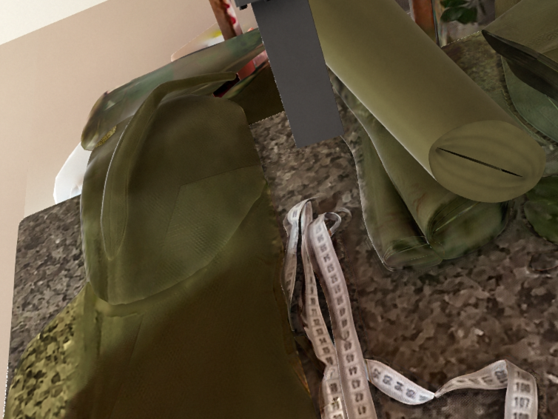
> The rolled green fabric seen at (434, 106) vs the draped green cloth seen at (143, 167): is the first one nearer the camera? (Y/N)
Y
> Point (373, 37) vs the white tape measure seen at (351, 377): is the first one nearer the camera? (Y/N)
N
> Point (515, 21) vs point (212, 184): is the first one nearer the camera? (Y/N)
Y
